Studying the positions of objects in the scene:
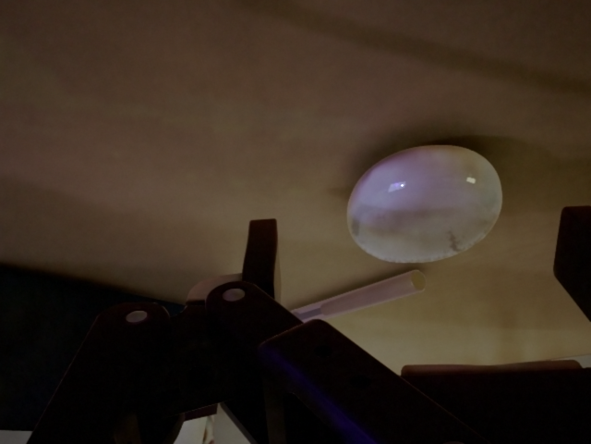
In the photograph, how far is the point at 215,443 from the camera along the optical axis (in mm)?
1260

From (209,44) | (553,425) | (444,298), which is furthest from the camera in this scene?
(444,298)

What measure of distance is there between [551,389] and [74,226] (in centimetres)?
15.5

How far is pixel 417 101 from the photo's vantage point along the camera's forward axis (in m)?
0.126

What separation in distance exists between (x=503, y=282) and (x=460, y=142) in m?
0.175

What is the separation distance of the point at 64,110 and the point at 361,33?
65mm

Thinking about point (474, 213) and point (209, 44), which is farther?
point (474, 213)

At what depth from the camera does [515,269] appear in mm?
274

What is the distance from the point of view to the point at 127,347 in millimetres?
100

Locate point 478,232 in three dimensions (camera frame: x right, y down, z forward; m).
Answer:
(0.048, 0.003, 0.152)

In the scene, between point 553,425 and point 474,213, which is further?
point 474,213

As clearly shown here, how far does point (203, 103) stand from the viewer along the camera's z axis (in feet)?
0.404

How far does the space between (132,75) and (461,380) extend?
82 millimetres

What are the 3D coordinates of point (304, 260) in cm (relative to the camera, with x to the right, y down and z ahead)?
(0.4, 1.6, 24.4)

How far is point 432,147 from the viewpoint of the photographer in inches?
5.37

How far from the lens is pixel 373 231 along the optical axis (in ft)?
0.500

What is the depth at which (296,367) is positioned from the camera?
0.087 meters

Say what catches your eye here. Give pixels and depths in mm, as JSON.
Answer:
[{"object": "white egg-shaped container", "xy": [431, 195], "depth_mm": 135}, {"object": "thin pen", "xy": [414, 283], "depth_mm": 259}]
